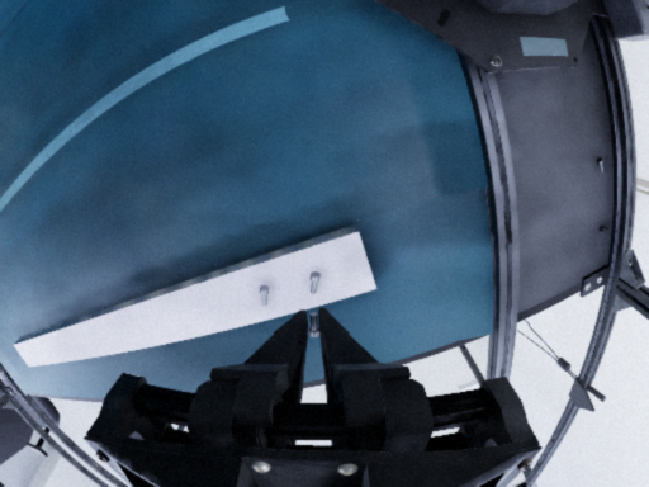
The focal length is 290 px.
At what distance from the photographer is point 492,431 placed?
0.250 feet

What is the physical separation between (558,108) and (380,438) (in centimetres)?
25.5

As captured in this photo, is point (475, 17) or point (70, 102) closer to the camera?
point (475, 17)

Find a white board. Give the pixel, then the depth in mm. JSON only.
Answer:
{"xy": [235, 291], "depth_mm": 198}

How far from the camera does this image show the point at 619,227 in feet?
0.620

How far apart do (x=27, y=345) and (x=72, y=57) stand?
0.383 meters

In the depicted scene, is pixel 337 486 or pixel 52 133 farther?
pixel 52 133

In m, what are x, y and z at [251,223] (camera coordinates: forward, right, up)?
(0.196, -0.050, 0.014)

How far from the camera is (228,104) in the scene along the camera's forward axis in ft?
0.547

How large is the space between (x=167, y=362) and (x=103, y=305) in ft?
0.287

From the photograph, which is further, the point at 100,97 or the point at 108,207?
the point at 108,207

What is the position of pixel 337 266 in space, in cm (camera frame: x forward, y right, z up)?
(19.1, 0.9, -1.5)

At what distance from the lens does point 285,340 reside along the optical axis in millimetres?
127

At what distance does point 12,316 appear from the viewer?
0.793 feet

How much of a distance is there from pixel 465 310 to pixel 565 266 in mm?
119

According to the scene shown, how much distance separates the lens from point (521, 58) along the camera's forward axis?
0.414ft

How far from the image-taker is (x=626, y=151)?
0.493 ft

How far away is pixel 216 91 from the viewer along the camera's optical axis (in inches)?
6.42
